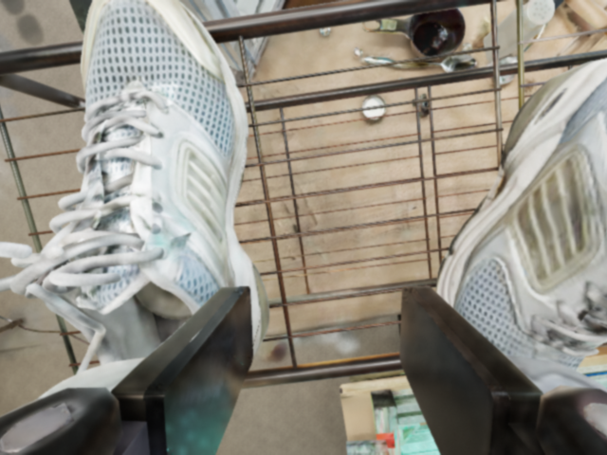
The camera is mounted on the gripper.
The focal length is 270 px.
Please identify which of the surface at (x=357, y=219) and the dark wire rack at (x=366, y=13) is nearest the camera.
the dark wire rack at (x=366, y=13)
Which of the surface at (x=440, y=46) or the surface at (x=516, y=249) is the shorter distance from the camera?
the surface at (x=516, y=249)
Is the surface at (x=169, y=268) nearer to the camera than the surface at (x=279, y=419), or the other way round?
the surface at (x=169, y=268)
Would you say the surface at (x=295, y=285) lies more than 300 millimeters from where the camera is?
yes
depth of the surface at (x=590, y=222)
roughly 134 millimeters
